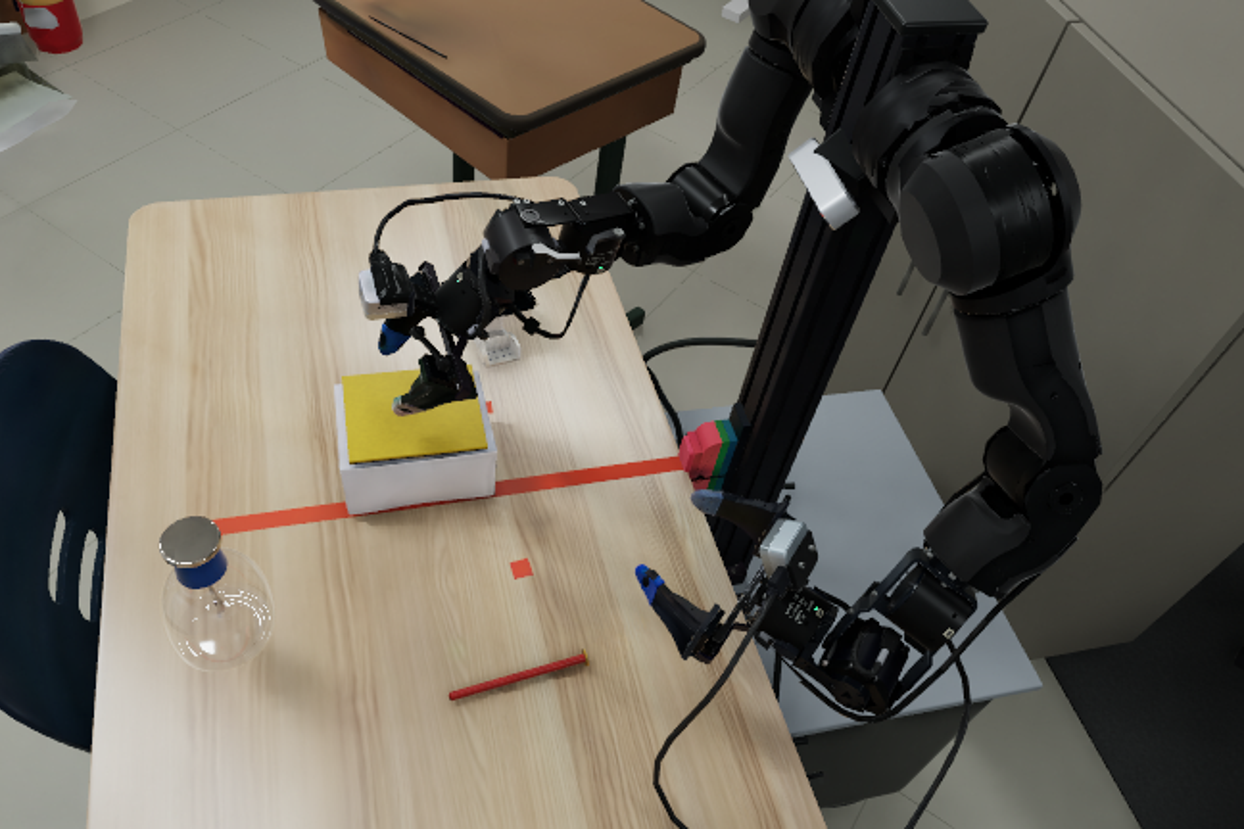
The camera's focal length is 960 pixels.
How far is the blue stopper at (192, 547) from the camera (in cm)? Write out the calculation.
Physical size ≈ 6.1 cm
Endpoints: (182, 518), (205, 586)
Apparent size = √((205 − 182)² + (586 − 518)²) = 72 px
Depth = focal length × physical size ÷ apparent size = 960 × 6.1 ÷ 72 = 81.3 cm
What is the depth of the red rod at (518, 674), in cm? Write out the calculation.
Physical size ≈ 13.0 cm
Endpoints: (451, 692), (587, 656)
Apparent size = √((587 − 451)² + (692 − 656)²) = 141 px
Depth = focal length × physical size ÷ apparent size = 960 × 13.0 ÷ 141 = 88.5 cm
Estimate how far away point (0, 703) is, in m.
0.795
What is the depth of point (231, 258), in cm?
123.3
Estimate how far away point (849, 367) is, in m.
1.917
